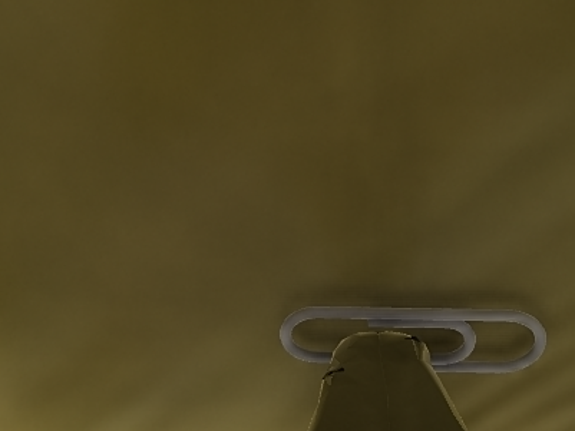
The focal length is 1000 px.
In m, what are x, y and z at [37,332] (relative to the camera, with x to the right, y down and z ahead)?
(-0.027, 0.013, 0.112)

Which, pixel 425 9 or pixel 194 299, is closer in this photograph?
pixel 425 9

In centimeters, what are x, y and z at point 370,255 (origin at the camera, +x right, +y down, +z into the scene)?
(0.9, 0.4, 10.3)

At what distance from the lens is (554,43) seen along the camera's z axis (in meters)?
0.087

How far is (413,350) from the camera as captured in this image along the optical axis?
93mm

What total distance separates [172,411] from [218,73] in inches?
1.82

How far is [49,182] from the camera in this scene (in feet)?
0.325

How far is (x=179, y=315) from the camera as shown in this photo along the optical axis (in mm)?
109

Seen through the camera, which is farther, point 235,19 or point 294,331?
point 294,331

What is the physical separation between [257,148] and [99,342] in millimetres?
32

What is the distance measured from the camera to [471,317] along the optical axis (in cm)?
10.5

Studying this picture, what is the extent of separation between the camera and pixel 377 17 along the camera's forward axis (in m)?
0.086

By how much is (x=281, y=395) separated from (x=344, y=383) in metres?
0.030

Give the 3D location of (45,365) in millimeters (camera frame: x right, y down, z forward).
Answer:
(-27, 17, 115)

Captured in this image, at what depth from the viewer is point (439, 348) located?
111mm

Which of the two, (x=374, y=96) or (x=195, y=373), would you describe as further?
(x=195, y=373)

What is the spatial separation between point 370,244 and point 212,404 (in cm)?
3.0

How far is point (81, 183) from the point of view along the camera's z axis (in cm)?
9.9

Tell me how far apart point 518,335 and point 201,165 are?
40mm

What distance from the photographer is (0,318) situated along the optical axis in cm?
11.1
